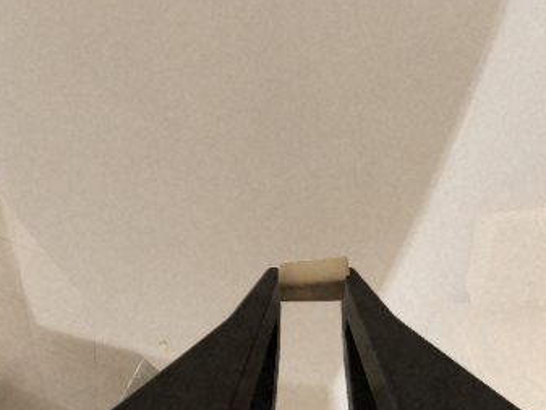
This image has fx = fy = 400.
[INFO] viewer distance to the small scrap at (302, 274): 4.2 inches
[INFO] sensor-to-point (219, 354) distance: 2.6 inches
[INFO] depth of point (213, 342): 2.7 inches
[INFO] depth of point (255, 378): 2.7 inches
